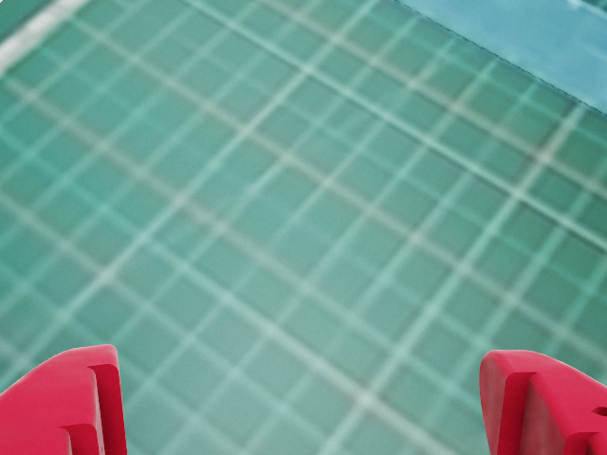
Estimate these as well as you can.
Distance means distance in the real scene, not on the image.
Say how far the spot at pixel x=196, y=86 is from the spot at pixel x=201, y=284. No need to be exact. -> ~4 cm.
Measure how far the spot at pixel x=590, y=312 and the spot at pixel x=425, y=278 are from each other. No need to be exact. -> ~3 cm.
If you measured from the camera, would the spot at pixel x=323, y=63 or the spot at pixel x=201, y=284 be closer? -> The spot at pixel x=201, y=284.
